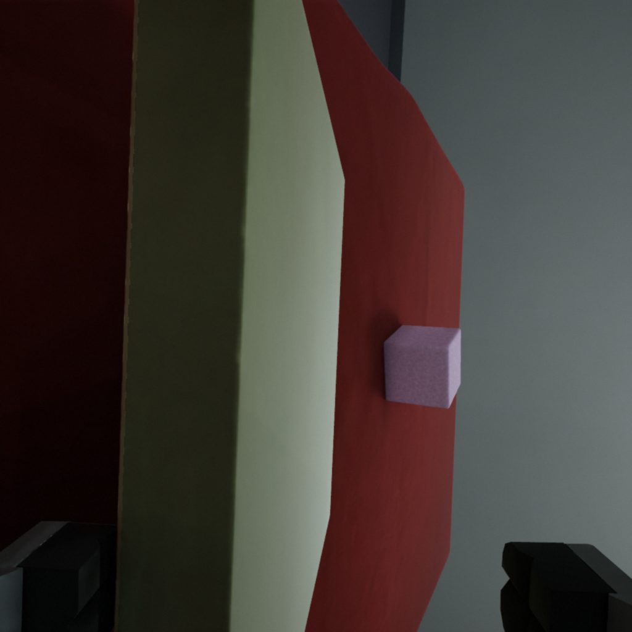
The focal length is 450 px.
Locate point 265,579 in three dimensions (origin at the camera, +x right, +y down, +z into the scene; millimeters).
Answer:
(-11, 58, 101)

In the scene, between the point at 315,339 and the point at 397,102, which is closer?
the point at 315,339

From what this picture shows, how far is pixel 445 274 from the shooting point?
64.4 cm

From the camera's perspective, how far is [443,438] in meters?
0.693

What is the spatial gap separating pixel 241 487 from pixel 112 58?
0.469 ft

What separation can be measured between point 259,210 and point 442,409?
0.643 m

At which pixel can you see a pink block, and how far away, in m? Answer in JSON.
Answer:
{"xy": [427, 359], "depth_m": 0.396}

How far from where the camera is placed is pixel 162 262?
0.246 ft

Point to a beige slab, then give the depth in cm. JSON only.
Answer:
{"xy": [253, 262], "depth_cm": 7.9}

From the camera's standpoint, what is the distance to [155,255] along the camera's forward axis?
0.075 metres

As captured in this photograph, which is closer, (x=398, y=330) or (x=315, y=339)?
(x=315, y=339)

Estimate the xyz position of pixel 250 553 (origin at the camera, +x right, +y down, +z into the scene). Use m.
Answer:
(-0.012, 0.045, 0.086)

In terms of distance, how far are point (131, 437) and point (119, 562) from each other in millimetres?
21

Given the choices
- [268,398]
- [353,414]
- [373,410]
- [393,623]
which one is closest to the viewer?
[268,398]

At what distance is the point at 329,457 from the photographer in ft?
0.836

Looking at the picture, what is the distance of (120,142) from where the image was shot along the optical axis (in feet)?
0.498

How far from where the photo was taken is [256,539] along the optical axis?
9.1 cm

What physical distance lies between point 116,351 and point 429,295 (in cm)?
46.2

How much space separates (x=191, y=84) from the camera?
7.4cm
